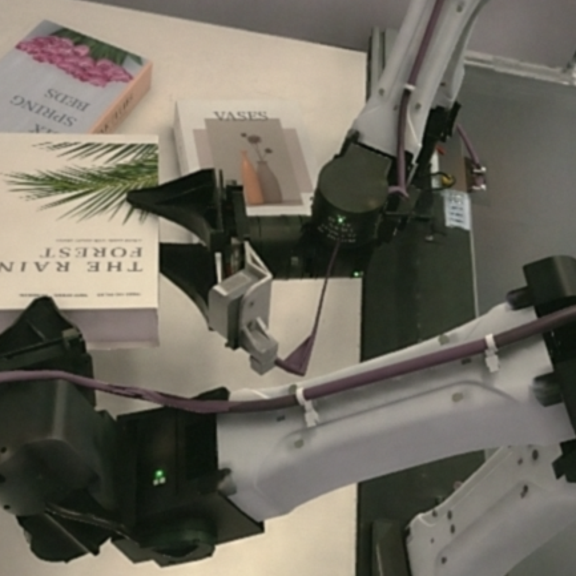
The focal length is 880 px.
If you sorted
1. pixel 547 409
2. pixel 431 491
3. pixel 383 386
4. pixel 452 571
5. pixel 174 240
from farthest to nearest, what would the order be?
pixel 174 240 > pixel 431 491 > pixel 452 571 > pixel 383 386 > pixel 547 409

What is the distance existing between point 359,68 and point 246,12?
21.5cm

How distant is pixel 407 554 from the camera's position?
639 mm

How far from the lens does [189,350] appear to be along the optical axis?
2.969 feet

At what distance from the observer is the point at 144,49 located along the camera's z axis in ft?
3.992

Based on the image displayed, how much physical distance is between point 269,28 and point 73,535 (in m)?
1.049

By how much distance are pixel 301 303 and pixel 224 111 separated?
0.922ft

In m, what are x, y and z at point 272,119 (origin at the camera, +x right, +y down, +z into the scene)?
(-0.020, -0.209, 1.097)

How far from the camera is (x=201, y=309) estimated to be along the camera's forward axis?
2.517 ft

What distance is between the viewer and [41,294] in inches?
25.91

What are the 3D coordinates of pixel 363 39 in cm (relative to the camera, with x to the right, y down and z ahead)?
(11.7, -38.4, 137.9)

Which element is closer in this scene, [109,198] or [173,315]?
[109,198]

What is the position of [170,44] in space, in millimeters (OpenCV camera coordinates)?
(-163, -338, 1234)

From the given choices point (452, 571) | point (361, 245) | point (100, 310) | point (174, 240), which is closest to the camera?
point (452, 571)

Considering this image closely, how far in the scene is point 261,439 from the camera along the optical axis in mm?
460

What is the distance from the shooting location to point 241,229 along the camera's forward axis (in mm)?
724

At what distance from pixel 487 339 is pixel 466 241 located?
672mm

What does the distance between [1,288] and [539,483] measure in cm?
41.0

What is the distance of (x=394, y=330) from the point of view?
97.4cm

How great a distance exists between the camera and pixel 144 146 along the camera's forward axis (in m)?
0.849

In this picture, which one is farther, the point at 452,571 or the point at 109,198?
the point at 109,198

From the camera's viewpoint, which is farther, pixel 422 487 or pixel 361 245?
pixel 422 487

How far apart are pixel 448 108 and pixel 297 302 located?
0.924 feet
